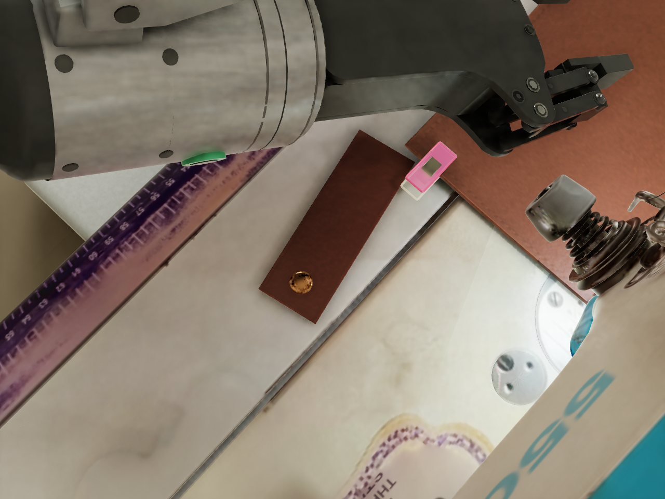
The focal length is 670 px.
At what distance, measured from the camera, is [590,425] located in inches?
4.31

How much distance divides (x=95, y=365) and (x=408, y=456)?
0.458 feet

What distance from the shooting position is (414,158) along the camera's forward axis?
1.038 ft

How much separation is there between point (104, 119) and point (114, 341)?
151mm

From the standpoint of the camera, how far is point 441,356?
0.968ft

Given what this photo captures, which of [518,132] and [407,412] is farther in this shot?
[407,412]

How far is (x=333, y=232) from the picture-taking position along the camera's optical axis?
0.997 ft

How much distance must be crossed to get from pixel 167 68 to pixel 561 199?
10.7cm

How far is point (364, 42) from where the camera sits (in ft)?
0.681

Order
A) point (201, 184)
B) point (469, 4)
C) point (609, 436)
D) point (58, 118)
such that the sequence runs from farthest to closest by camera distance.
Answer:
point (201, 184), point (469, 4), point (58, 118), point (609, 436)

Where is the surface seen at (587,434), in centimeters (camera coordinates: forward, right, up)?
(10.7, 4.1, -3.0)

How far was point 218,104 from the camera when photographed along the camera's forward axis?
0.587 feet

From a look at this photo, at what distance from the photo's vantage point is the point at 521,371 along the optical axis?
295mm

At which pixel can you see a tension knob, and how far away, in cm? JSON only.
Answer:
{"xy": [565, 205], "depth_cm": 17.7}

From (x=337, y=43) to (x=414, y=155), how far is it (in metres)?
0.122

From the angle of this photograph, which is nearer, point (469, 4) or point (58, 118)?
point (58, 118)

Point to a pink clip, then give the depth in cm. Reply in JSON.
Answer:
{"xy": [440, 157], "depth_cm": 30.2}

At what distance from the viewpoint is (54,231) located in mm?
1056

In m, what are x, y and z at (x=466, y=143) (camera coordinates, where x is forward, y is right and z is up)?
(0.311, 0.062, 0.049)
